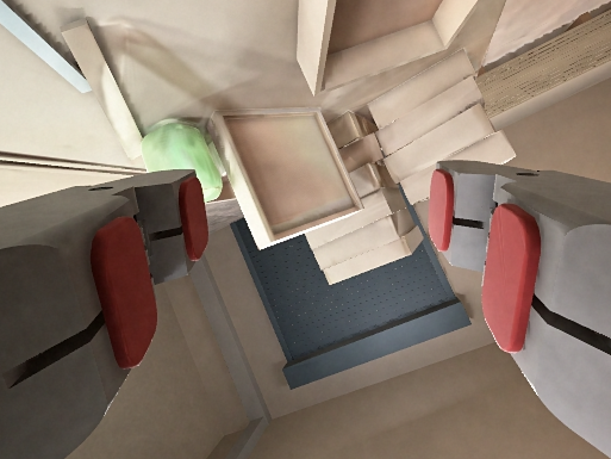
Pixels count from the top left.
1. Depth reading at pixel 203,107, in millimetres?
433 mm
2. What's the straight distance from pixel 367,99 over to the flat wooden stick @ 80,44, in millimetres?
485 mm
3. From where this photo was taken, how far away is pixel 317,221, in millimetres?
488 mm
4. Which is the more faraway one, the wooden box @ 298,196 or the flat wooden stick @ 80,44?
The wooden box
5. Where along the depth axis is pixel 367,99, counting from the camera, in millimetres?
624 mm
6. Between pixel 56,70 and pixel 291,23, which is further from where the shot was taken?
Pixel 291,23
